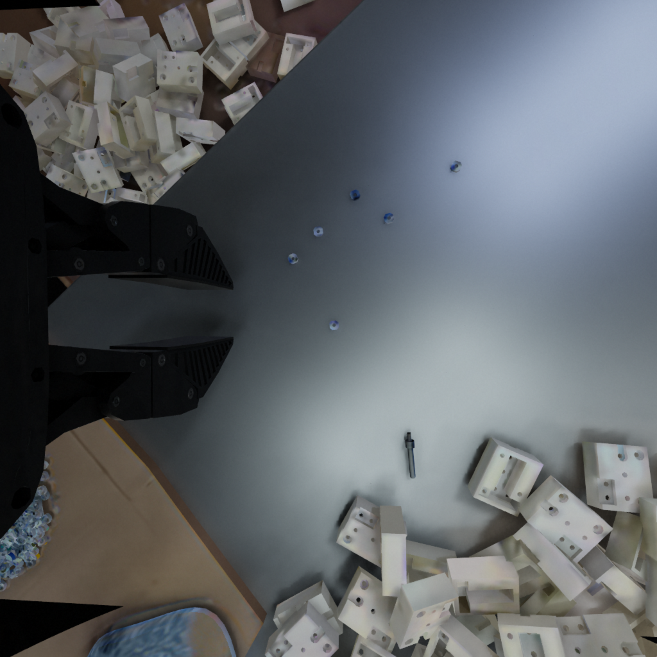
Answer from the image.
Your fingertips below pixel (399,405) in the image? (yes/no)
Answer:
no
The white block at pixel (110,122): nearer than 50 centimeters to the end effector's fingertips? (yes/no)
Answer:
yes
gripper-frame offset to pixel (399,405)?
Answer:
10.8 centimeters to the right, 5.8 centimeters down and 3.6 centimeters forward
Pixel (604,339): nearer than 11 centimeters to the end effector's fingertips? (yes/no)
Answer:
no
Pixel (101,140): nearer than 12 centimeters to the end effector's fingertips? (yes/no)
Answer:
no
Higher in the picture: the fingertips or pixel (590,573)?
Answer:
the fingertips
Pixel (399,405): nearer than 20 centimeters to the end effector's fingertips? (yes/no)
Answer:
yes
